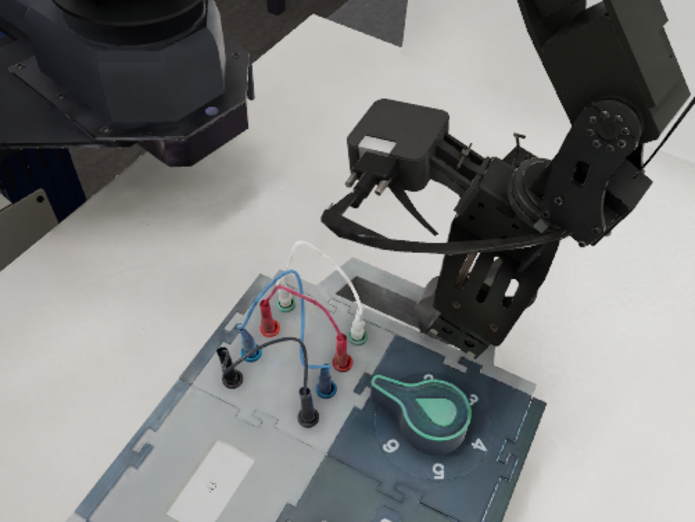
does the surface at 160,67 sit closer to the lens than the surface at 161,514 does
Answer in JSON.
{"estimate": false}
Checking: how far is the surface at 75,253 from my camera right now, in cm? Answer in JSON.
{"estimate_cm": 61.5}
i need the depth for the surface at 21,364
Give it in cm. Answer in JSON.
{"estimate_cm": 54.0}
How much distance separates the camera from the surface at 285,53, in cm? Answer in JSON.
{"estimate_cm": 82.5}
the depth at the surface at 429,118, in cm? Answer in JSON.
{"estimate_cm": 39.4}
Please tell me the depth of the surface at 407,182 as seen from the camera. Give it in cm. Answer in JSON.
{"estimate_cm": 38.6}
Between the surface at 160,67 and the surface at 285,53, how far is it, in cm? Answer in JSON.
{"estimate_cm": 32.1}
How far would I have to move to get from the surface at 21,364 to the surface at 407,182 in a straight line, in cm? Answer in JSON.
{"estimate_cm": 35.5}
